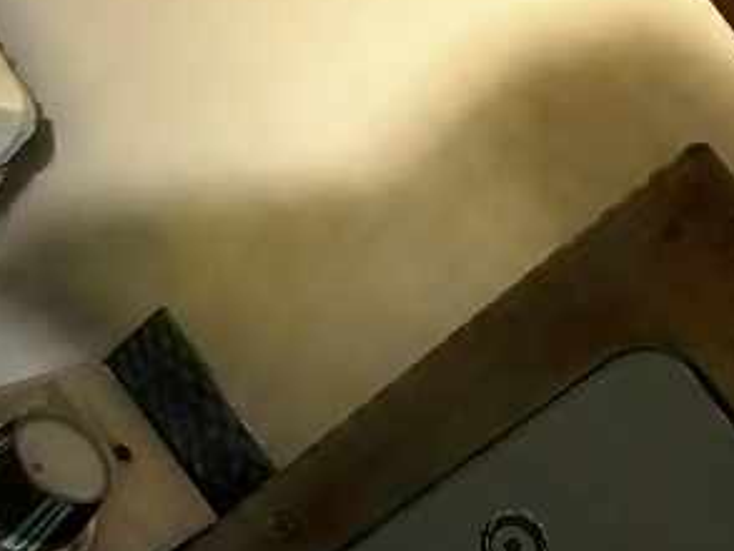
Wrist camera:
Depth of the surface at (103,494) from the viewer? 23.3 cm.
Of the two, the surface at (705,199) and the surface at (344,254), which one is farther back? The surface at (344,254).
Between the surface at (344,254) and the surface at (497,434), what's the distance? 10.1 cm.
Depth comparison between the surface at (497,434) and the surface at (524,81): which is farther? The surface at (524,81).
Can you tell how far the surface at (514,96) is from the camera? 27.3 cm.
Give me the depth of the surface at (264,86). 30.2 cm.
Judging from the image, how far is the surface at (264,86) from the surface at (103,494)? 14.1 cm.
